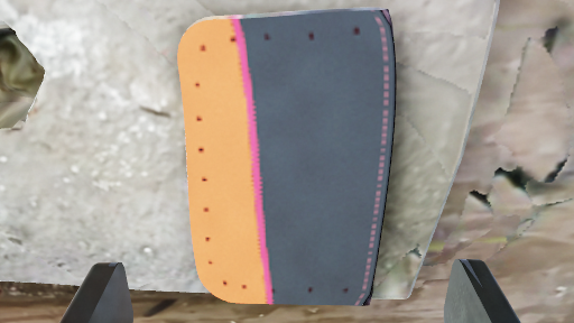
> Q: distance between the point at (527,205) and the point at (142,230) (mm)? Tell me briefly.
Straight line: 164 millimeters.
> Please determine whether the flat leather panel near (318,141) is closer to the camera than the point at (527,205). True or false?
true
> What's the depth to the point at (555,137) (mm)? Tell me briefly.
It's about 192 millimeters away.
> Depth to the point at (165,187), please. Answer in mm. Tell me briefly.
It's about 172 millimeters away.
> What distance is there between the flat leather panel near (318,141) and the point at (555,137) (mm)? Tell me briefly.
~105 millimeters
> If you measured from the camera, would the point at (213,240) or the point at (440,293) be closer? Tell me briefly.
Pretty sure it's the point at (213,240).
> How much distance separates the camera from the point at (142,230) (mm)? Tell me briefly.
Roughly 181 millimeters from the viewpoint.
